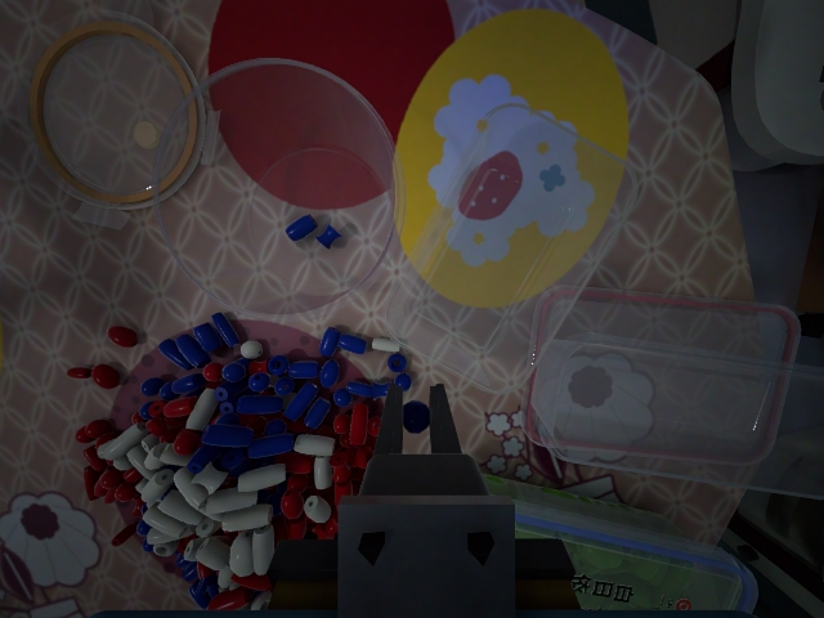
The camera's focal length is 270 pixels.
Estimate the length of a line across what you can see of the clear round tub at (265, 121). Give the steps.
Actual size: about 15.4 cm
Edge pixels: (278, 58), (278, 321)
Apparent size = 321 - 58 = 263 px
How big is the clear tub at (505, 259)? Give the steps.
Actual size: about 17.8 cm
Edge pixels: (440, 367), (574, 132)
Apparent size = sqrt((574 - 440)^2 + (367 - 132)^2) = 271 px
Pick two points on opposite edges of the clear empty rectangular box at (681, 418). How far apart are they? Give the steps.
Actual size: about 8.8 cm
Edge pixels: (673, 477), (692, 347)
Apparent size = sqrt((692 - 673)^2 + (477 - 347)^2) = 131 px
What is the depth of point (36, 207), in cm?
23.8
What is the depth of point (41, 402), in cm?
25.6
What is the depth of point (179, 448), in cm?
20.1
